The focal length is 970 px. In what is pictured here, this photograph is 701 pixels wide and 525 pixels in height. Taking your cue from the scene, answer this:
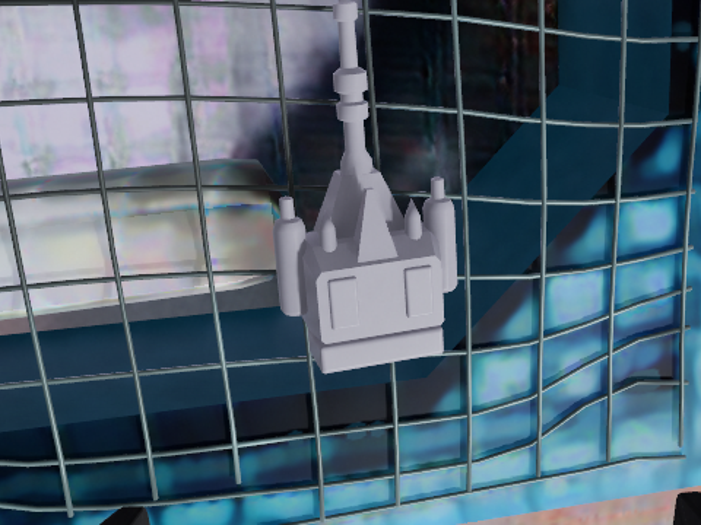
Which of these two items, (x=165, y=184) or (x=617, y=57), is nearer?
(x=165, y=184)

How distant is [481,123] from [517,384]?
0.225 ft

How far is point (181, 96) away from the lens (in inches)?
6.88

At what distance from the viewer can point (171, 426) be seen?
0.635 ft

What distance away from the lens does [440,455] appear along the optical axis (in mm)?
211

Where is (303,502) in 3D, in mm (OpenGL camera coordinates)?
(-10, -51, -206)

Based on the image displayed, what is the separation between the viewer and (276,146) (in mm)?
230

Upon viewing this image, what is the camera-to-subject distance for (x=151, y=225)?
7.21 inches

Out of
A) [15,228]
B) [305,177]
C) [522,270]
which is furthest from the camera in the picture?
[305,177]

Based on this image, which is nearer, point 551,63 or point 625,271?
point 625,271

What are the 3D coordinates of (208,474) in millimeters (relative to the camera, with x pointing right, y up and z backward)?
(-29, -43, -199)

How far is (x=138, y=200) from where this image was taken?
0.184 m

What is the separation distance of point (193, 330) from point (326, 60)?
71mm

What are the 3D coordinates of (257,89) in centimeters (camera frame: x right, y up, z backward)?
(-2.1, 4.0, -22.5)

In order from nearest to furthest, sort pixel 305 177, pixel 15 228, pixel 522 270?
pixel 15 228, pixel 522 270, pixel 305 177

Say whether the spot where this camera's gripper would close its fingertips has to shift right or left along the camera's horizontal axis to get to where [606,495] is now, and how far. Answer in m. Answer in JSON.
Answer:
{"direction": "right", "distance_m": 0.053}

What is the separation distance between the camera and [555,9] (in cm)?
23.7

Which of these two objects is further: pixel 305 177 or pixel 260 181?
pixel 305 177

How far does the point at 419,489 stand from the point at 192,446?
5.1cm

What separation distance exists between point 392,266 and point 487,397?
52mm

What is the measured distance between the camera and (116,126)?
8.65 inches

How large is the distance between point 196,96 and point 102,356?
0.070 meters

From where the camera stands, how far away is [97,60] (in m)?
0.215

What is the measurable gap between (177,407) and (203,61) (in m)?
0.079

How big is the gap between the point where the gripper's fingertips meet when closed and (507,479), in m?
0.107

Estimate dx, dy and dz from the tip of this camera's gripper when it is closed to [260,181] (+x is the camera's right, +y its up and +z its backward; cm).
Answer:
(-2.5, 4.9, -7.6)
